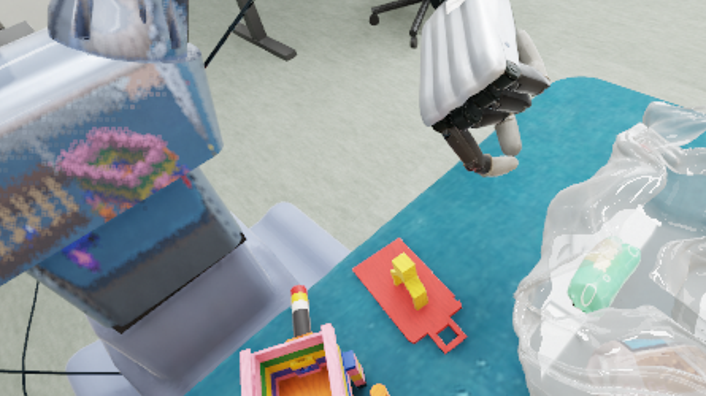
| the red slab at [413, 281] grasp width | 72 mm |
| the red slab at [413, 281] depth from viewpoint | 482 mm |
